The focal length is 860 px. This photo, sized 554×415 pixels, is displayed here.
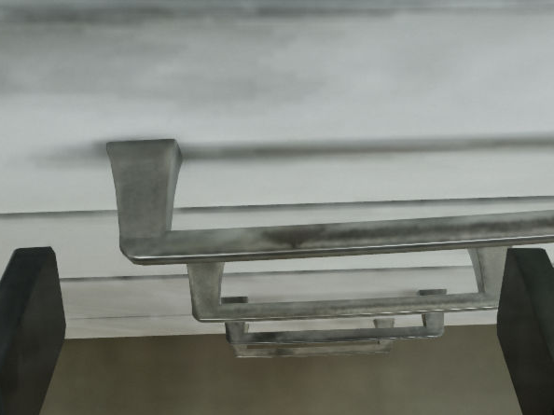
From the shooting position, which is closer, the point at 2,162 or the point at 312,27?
the point at 312,27

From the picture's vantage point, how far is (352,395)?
3.198ft

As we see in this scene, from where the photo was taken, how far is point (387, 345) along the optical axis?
0.763 m

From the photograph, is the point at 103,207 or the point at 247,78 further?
the point at 103,207

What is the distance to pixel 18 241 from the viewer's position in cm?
35.2

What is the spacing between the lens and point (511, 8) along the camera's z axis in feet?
0.497

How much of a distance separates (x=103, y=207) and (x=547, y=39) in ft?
0.574

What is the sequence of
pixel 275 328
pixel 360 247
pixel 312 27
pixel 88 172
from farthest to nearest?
pixel 275 328 > pixel 88 172 > pixel 360 247 > pixel 312 27

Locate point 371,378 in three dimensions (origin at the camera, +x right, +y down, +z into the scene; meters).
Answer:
(0.108, 0.194, 0.979)

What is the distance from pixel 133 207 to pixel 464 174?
0.353 feet

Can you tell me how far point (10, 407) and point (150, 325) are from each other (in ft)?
2.064

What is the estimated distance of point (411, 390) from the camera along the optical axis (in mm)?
976

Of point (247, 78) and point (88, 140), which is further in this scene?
point (88, 140)

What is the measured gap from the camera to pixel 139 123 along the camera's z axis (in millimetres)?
207

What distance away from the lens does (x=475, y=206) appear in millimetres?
314

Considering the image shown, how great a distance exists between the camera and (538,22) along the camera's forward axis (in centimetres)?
15.7

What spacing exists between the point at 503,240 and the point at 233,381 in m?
0.790

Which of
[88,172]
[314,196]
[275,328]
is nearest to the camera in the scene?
[88,172]

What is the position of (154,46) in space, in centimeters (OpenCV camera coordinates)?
(-2.3, -3.1, 16.2)

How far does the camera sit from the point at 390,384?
0.977 m

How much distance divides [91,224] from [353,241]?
0.139 m

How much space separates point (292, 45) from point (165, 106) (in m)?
0.044

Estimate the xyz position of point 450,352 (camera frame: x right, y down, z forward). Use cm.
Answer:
(19.8, 16.6, 98.5)
